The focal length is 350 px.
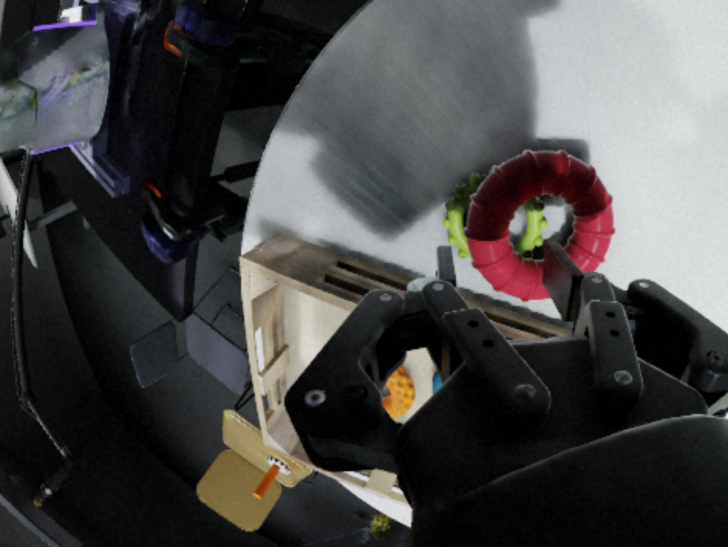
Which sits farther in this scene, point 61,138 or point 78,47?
point 61,138

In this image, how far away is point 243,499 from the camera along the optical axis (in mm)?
1414

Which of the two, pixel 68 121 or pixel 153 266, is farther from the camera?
pixel 153 266

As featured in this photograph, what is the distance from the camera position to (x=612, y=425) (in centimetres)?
6.0

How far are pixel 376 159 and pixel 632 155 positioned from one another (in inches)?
6.69

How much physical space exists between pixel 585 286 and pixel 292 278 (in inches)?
7.19

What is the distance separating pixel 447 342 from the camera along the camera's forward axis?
10.0cm

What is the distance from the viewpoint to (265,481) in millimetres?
1259

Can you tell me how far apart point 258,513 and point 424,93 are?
184.1 cm

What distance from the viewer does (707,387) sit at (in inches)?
2.41

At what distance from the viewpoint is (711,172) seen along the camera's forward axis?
0.138 metres

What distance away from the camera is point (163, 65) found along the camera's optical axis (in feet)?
0.908

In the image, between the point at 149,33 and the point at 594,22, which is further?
the point at 149,33

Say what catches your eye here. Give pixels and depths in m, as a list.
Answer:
- red ring (486, 209): 0.176 m
- grey chair (149, 366): 1.561 m

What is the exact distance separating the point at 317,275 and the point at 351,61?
14.9cm

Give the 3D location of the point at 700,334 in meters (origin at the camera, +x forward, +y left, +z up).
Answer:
(0.071, -0.102, -0.021)

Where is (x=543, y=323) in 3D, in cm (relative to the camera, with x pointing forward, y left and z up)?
(23.3, -13.0, -3.8)

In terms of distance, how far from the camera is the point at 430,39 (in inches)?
7.04
